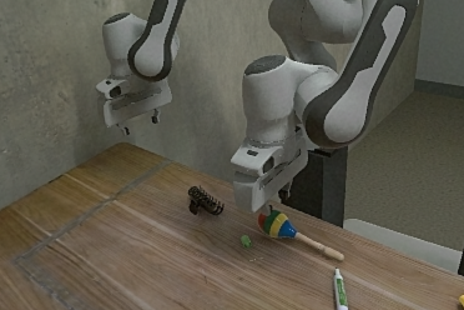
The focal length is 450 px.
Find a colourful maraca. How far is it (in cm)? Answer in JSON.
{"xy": [273, 229], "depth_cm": 92.6}
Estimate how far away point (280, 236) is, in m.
0.934
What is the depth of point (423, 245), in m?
1.560
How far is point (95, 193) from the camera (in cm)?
119.2
